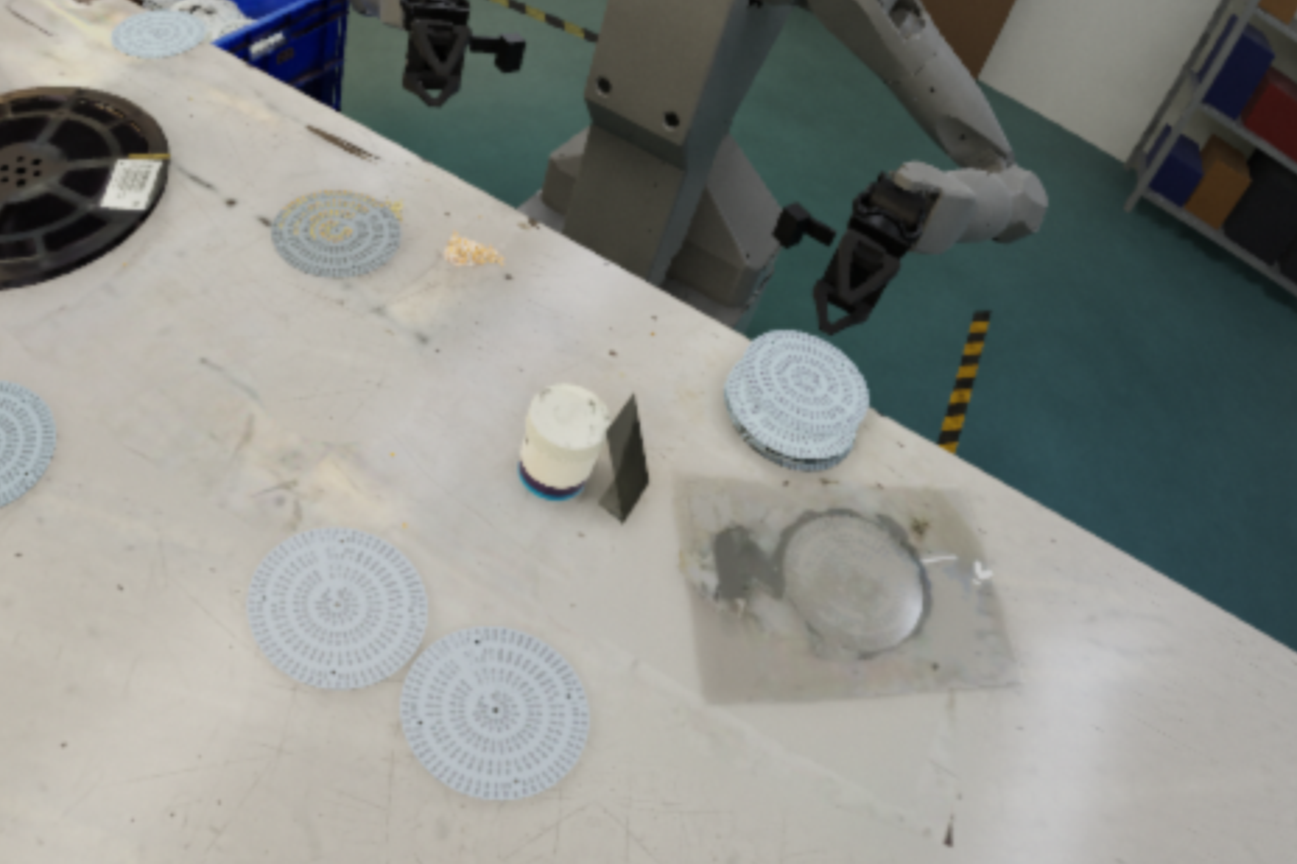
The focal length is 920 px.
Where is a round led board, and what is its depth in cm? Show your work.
Location: (364, 233)
Edge pixels: (271, 233), (402, 233)
Size in pixels = 402 - 271 = 131 px
Real size ≈ 12.9 cm
Depth = focal length * real size / size in pixels = 920 * 12.9 / 131 = 90.6 cm
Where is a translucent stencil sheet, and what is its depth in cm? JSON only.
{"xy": [795, 549], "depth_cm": 72.3}
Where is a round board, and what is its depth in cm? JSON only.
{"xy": [373, 644], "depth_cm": 58.2}
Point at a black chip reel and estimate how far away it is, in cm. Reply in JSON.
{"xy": [4, 227], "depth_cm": 74.5}
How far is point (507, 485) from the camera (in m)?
0.708
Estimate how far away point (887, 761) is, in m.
0.600
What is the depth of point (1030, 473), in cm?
199.8
